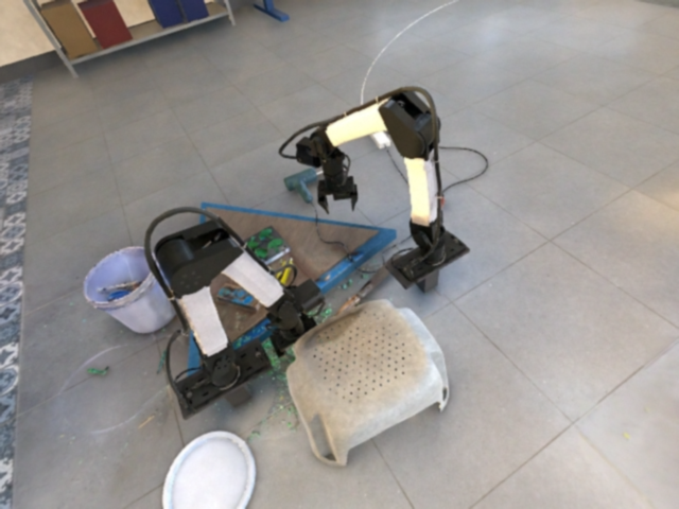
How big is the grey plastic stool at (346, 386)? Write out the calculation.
Physical size ≈ 32.5 cm
Endpoints: (299, 413), (433, 337)
Size in the image = sqrt((433 - 299)^2 + (413 - 337)^2) = 154 px
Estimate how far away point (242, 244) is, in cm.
66.3
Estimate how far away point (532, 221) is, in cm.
123.9
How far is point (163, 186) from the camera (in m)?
1.68
